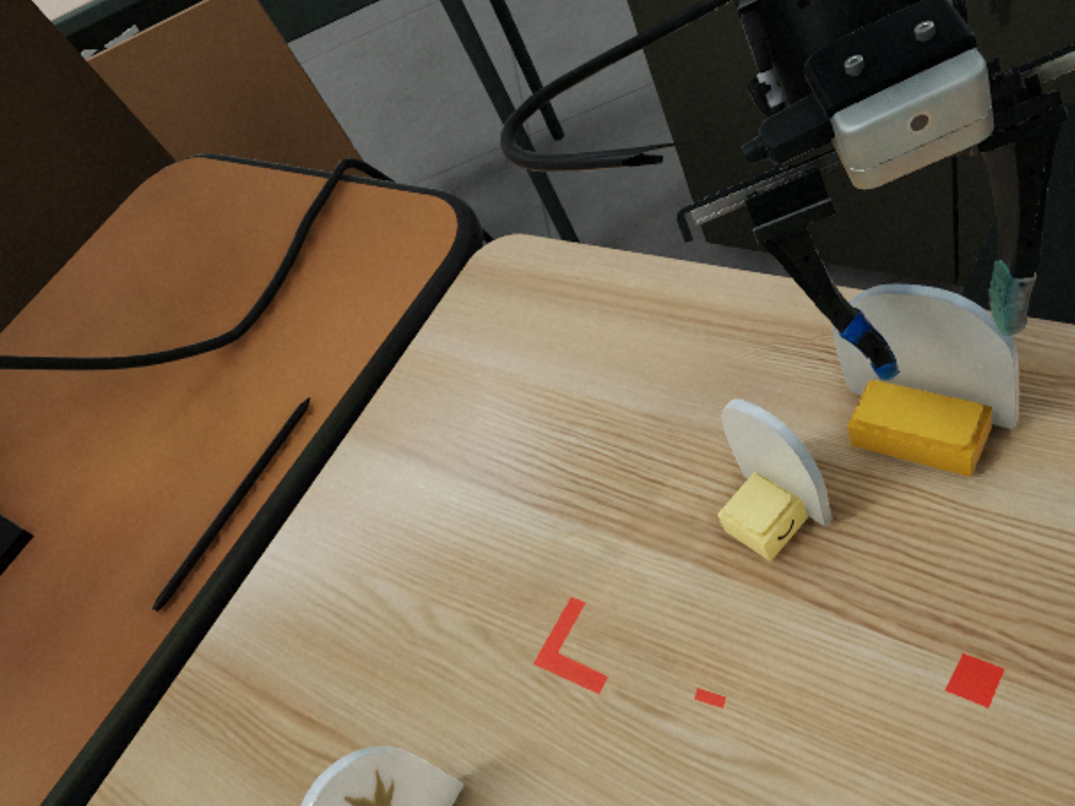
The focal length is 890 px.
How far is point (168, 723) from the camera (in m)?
0.540
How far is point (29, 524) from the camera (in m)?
0.671
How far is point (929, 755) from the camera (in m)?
0.391
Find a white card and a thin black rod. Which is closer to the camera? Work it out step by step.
White card: pixel (775, 490), depth ≈ 45.9 cm
Thin black rod: pixel (294, 421), depth ≈ 62.7 cm
Comparison: 45.9 < 62.7
Closer: white card
